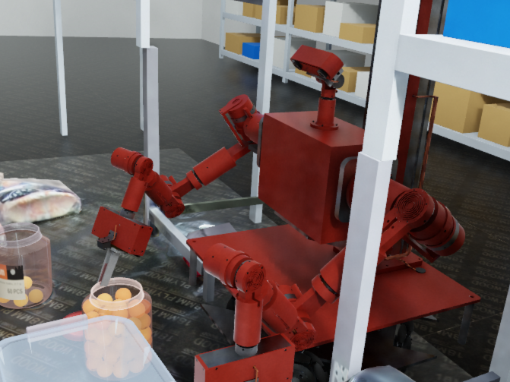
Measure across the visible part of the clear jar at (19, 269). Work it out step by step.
Physical span ≈ 25.4 cm
Edge pixels: (18, 222), (21, 308)
Apparent span = √((21 - 18)² + (308 - 222)²) = 86 px
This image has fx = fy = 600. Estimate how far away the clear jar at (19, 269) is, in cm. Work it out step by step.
Distance = focal length · physical span / apparent span = 600 · 25.4 / 86 = 177.2 cm
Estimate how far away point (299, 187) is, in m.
1.385
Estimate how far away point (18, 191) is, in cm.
229.4
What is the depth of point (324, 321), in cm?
133.2
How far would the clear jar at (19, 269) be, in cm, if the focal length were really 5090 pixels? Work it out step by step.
Distance = focal length · physical span / apparent span = 5090 · 25.4 / 86 = 1503.3 cm
